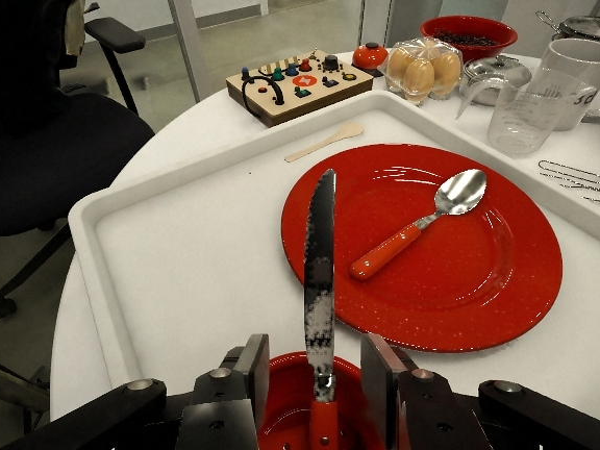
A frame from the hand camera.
[INFO] the spoon at x=458, y=200 camera range (millimetres): 364
[INFO] the knife at x=323, y=328 distance from lens (millimetres): 180
[INFO] farther object (the clear food carton at x=408, y=60 | the clear measuring cup at x=540, y=97): clear food carton
[INFO] range to the red bowl at x=489, y=27 (millimetres): 619
[INFO] point x=1, y=332 distance from viewpoint (millimetres): 1068
[INFO] camera distance point x=466, y=20 minus point x=577, y=321 (millimetres): 361
